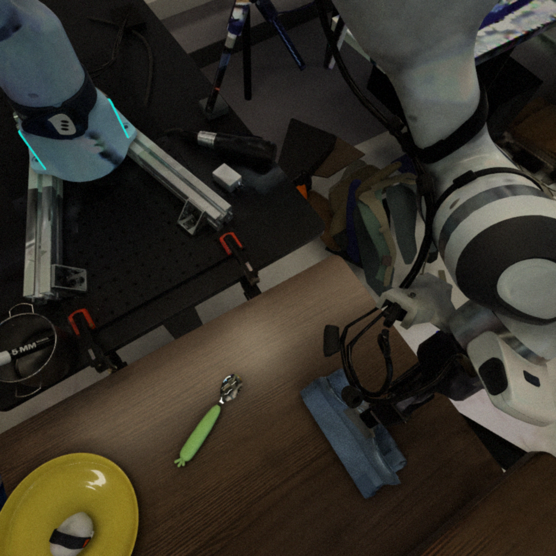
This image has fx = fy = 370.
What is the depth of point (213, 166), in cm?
72.8
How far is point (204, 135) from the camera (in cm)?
72.2
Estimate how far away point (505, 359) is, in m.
0.328
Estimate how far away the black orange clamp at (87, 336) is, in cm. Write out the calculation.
True size ≈ 11.3 cm
Edges: (71, 314), (114, 372)
Size in the image = sqrt((114 - 71)^2 + (372 - 314)^2) = 72 px
Depth = focal length * true size / size in the image = 370 * 11.3 / 72 = 58.1 cm
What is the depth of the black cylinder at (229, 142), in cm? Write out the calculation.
True size ≈ 19.7 cm
Edges: (183, 130), (276, 154)
Size in the image = sqrt((276 - 183)^2 + (154 - 130)^2) = 96 px
Depth = focal length * true size / size in the image = 370 * 19.7 / 96 = 75.9 cm
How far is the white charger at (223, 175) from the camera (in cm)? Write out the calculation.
True size ≈ 5.2 cm
Edges: (216, 169), (238, 186)
Size in the image = sqrt((238 - 216)^2 + (186 - 169)^2) = 28 px
Depth = focal length * true size / size in the image = 370 * 5.2 / 28 = 68.7 cm
